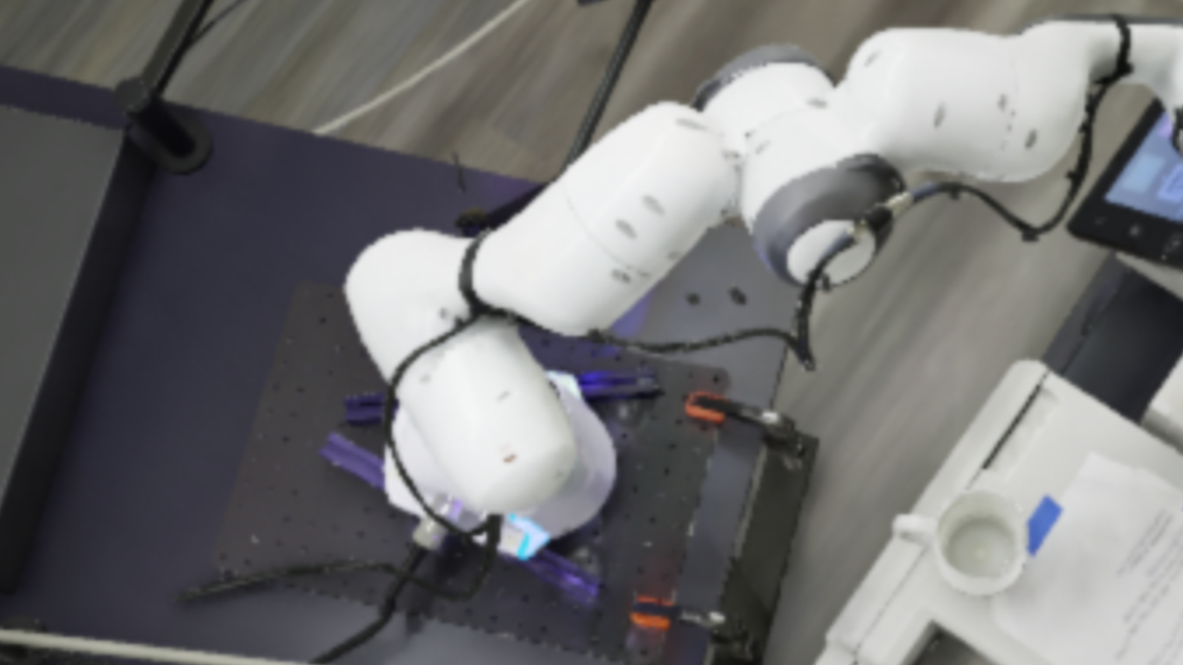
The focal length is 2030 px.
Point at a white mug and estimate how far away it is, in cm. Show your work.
Pixel: (971, 530)
Opposite edges: (938, 569), (1004, 495)
Size in pixels = sqrt((1004 - 938)^2 + (569 - 495)^2) = 99 px
Physical size: about 9.4 cm
Distance = focal length * physical size / size in pixels = 2030 * 9.4 / 99 = 192.7 cm
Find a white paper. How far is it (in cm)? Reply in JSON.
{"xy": [1174, 659], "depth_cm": 197.6}
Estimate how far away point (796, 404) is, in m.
3.088
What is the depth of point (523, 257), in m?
1.558
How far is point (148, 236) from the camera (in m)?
2.104
